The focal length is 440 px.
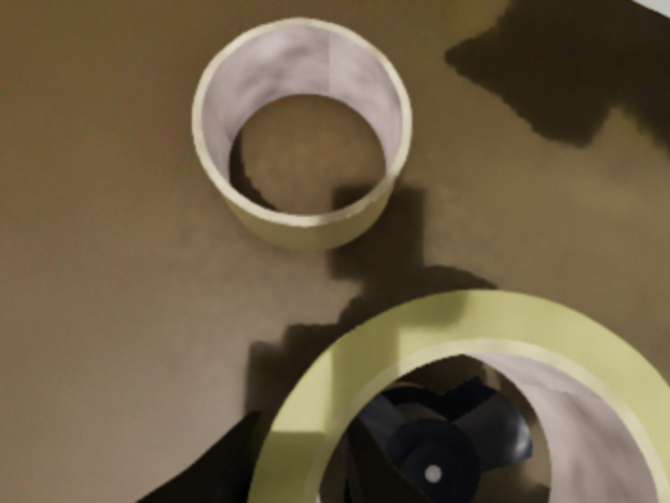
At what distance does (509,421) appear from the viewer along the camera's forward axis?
13.9 centimetres

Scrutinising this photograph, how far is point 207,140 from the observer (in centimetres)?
18.2

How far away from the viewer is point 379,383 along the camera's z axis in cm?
9.1

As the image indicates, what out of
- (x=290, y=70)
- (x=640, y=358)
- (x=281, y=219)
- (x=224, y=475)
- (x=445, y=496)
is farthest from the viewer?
(x=290, y=70)

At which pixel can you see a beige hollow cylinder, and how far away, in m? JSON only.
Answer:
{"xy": [294, 63], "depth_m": 0.205}

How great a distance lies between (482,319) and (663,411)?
4.5 cm

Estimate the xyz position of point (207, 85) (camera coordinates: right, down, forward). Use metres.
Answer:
(-0.047, -0.063, 0.177)

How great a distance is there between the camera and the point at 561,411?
116 millimetres

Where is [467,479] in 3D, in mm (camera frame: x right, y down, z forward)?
(45, 76, 138)

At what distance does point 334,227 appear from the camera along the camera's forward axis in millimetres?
174

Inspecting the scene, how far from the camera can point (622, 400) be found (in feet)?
0.296

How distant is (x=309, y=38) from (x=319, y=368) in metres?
0.149

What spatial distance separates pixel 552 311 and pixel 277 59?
0.160 m

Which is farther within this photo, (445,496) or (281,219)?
(281,219)

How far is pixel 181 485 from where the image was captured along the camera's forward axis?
68 mm

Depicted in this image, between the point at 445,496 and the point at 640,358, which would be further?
the point at 445,496

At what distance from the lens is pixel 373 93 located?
0.664ft

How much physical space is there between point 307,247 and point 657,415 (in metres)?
0.145
